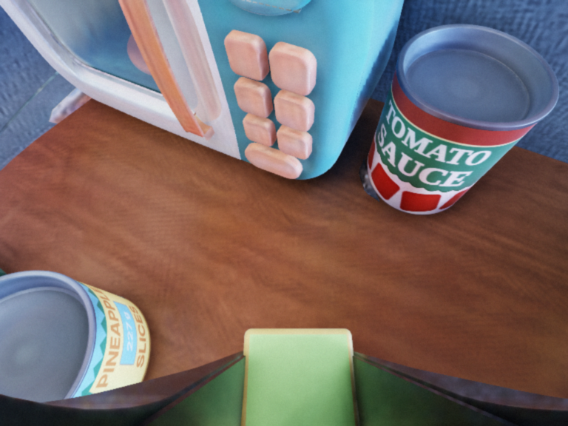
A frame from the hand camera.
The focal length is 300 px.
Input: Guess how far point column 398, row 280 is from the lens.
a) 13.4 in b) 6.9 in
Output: b
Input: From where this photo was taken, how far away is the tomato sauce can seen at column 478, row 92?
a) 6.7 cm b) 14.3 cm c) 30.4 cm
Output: b
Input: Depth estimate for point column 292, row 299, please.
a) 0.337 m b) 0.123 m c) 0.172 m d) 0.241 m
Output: c
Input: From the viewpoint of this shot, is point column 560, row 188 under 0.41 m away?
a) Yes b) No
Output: a
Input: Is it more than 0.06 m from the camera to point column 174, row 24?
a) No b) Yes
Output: b
